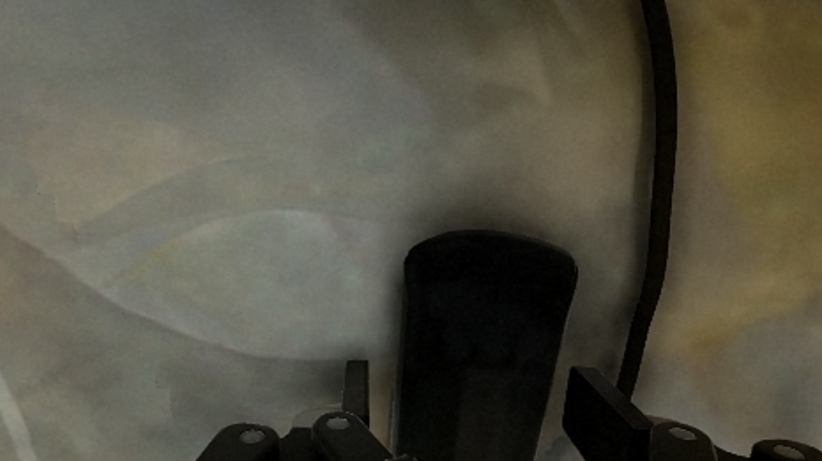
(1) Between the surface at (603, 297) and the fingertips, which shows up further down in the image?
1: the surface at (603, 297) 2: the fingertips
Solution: 2
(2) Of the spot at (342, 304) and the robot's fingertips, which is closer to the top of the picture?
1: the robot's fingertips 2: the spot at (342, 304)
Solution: 2
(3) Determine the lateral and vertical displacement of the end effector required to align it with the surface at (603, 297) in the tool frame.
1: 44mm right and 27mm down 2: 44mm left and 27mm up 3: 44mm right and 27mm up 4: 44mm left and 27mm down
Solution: 3
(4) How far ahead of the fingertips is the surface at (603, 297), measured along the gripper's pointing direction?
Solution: 8mm
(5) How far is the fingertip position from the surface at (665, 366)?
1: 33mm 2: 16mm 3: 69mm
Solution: 3
